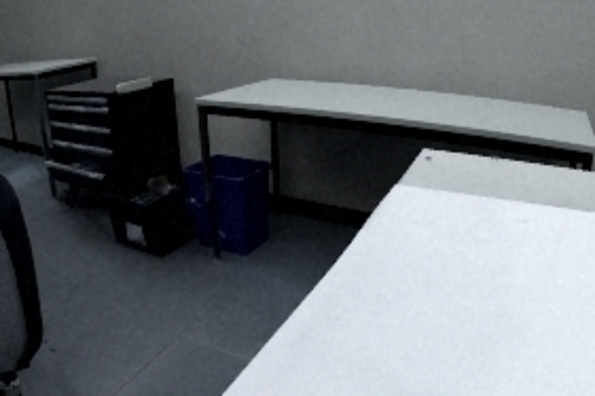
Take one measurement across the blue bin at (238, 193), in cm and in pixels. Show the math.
Physical span: about 48.1 cm
Endpoints: (235, 253), (241, 157)
Span in pixels = sqrt((241 - 235)^2 + (253 - 157)^2) = 96 px
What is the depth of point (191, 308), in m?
1.789
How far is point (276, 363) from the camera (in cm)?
23.5
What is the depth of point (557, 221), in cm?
39.7
